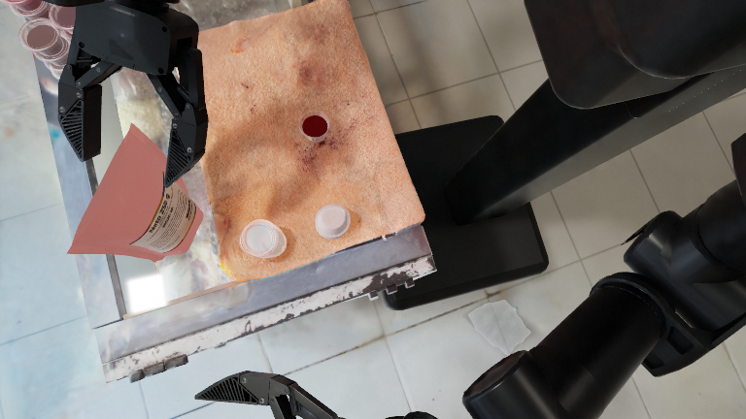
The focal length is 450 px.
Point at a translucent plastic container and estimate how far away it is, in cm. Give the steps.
Location: (265, 242)
Edge pixels: (238, 239), (275, 239)
Size in pixels = 275 - 238 = 37 px
True size: about 4.6 cm
Depth = focal length * true size / size in pixels = 450 * 4.6 / 37 = 55.9 cm
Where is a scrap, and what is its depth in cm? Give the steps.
Location: (490, 319)
Edge pixels: (481, 306), (519, 343)
Size in pixels = sqrt((519 - 481)^2 + (343 - 306)^2) = 53 px
True size: about 18.1 cm
Depth = focal length * true size / size in pixels = 450 * 18.1 / 53 = 153.7 cm
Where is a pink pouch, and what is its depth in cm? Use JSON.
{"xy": [129, 221], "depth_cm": 46.2}
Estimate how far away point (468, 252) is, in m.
1.448
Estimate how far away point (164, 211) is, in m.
0.513
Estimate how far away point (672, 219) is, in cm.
47.4
